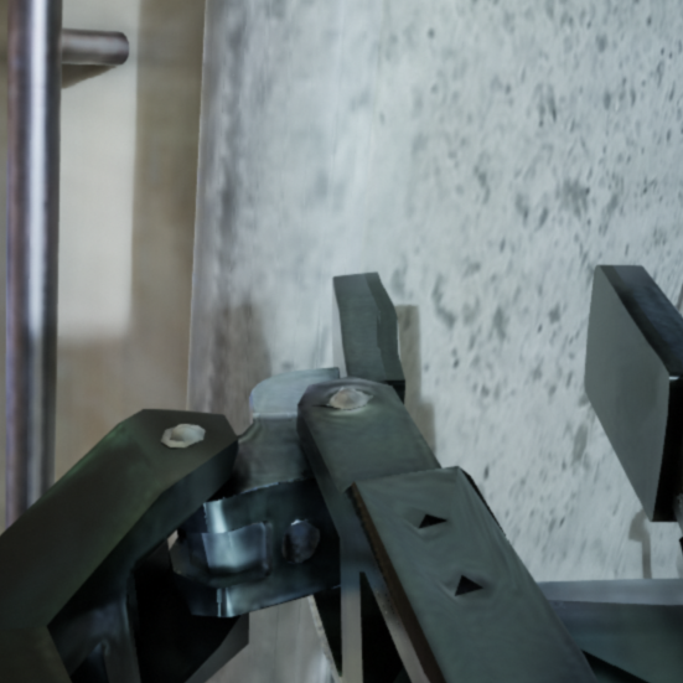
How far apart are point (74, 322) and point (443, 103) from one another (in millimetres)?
122

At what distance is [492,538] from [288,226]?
0.401ft

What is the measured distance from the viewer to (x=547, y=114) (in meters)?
0.26

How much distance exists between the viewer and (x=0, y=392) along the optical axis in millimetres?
321

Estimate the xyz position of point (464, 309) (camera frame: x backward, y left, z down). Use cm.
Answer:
(-25.1, -2.7, -0.7)

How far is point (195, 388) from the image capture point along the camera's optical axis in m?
0.23

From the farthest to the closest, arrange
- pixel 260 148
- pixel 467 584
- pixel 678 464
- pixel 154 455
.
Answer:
pixel 260 148
pixel 678 464
pixel 154 455
pixel 467 584

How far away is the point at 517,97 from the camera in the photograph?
0.819 feet

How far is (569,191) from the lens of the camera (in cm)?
28.0

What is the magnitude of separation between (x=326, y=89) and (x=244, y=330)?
4.9 cm

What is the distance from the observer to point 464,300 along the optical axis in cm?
25.0

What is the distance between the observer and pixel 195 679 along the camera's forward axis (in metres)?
0.12

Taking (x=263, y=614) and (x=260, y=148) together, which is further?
(x=263, y=614)

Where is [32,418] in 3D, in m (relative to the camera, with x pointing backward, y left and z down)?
(-0.267, 0.073, 0.018)

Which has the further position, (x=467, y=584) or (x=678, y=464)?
(x=678, y=464)

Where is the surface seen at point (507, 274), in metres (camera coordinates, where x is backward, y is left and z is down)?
(-0.264, -0.039, -0.016)

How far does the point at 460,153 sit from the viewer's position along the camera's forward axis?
23.6cm

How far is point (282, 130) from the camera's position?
20.6 cm

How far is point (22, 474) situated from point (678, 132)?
20.5cm

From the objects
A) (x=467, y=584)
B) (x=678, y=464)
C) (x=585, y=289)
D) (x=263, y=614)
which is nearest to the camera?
(x=467, y=584)

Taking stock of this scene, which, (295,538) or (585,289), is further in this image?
(585,289)

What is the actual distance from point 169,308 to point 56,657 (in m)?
0.19
